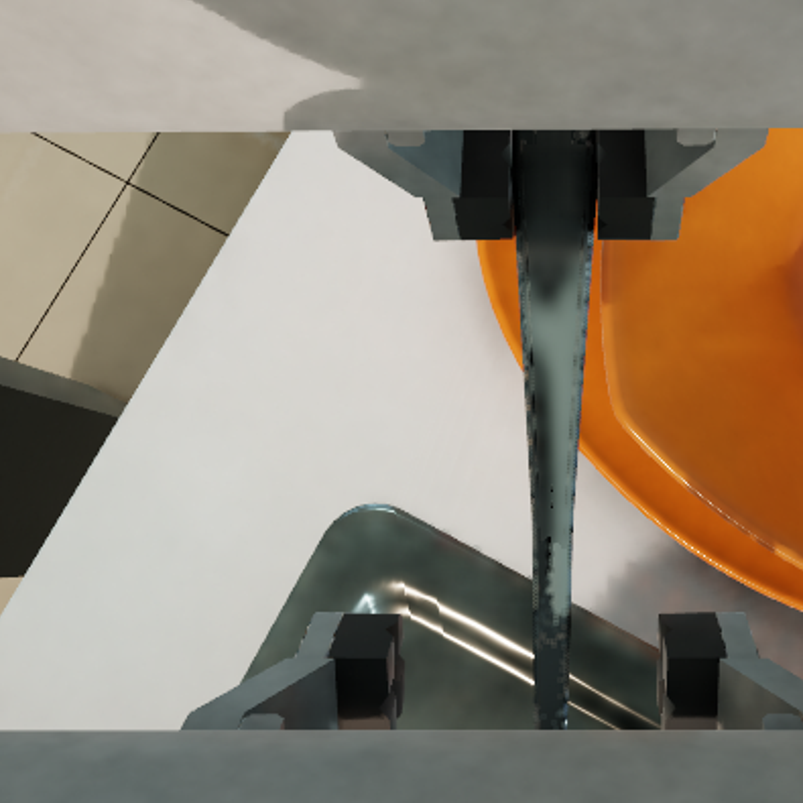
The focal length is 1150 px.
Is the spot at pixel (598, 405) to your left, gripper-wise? No.
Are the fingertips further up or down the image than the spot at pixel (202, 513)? Down.
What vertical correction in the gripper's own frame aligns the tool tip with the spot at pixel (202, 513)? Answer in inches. Down: 1.3in.
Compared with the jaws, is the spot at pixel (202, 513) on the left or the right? Left.
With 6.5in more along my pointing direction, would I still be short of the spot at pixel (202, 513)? No.
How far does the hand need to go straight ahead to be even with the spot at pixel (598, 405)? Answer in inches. 5.2in.
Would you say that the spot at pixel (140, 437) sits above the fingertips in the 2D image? Yes.
